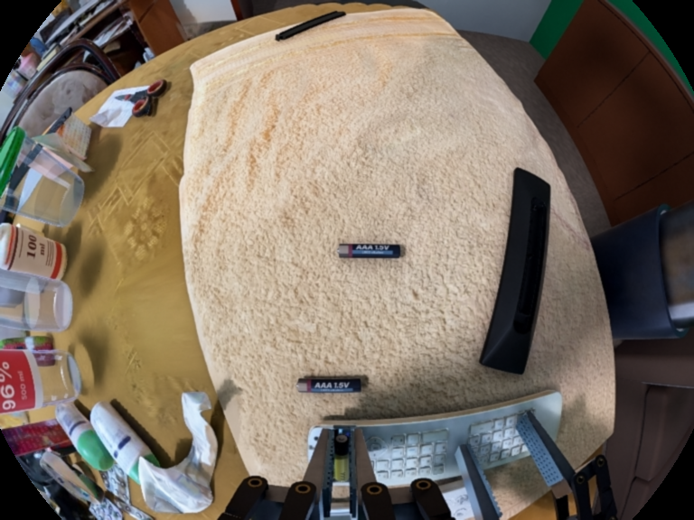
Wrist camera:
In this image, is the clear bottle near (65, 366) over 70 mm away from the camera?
Yes.
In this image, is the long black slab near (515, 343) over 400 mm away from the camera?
No.
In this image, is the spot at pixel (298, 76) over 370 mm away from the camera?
No.
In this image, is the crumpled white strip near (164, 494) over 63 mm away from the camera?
Yes.
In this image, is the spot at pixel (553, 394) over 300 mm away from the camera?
No.
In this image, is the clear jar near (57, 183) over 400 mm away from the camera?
No.
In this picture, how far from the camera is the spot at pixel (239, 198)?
~205 mm.
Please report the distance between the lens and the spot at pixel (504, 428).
~149 mm.
